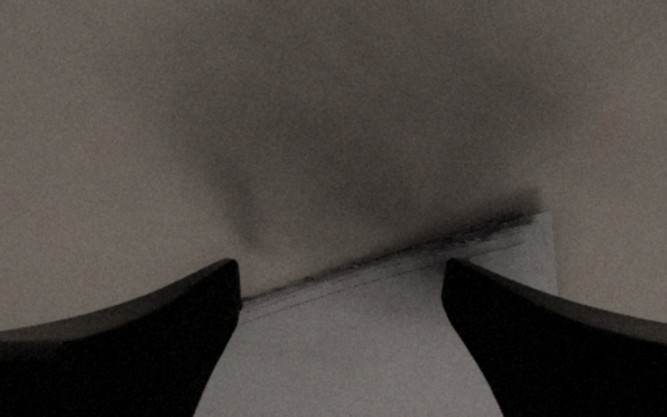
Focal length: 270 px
foreground pick, pixel <409, 59> vs pixel <495, 310> = pixel <495, 310>
proximity winner pixel <11, 5> vs pixel <22, 230> = pixel <11, 5>
viewer distance to pixel <645, 63> (m) = 0.110
pixel <11, 5> / pixel <409, 59> distance (m) = 0.152
pixel <207, 68> depth from viewpoint (m) = 0.109
pixel <446, 44> depth estimate (m) = 0.107
